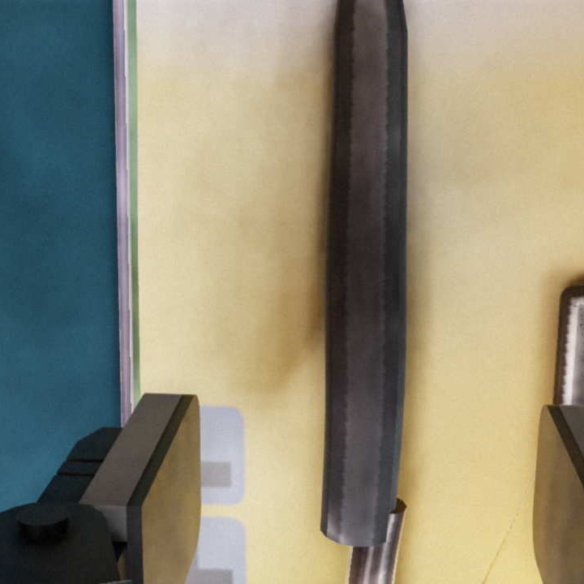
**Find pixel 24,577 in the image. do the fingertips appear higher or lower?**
higher

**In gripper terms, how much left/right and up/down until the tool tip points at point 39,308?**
5.0 cm to the left / 1.5 cm up

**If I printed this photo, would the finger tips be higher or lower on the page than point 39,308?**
lower

